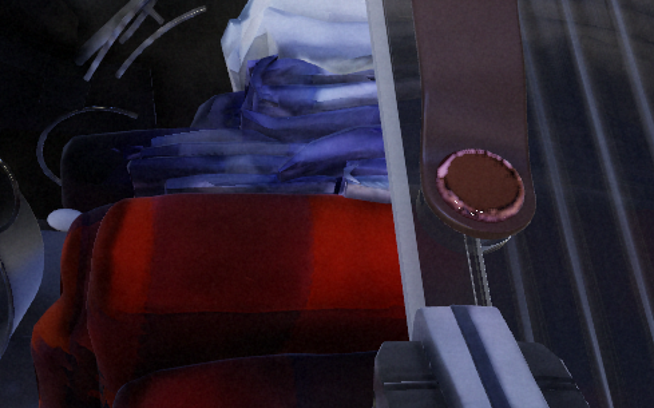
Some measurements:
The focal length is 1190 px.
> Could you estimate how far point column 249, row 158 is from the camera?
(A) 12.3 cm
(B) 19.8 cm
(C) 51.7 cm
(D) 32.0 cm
D
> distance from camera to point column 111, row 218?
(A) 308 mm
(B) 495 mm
A
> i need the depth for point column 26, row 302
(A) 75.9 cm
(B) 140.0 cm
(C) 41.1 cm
C
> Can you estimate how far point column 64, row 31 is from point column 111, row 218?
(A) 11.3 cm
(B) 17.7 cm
A
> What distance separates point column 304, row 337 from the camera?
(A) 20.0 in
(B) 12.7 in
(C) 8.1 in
B
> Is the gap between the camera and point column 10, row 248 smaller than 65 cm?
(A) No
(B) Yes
B
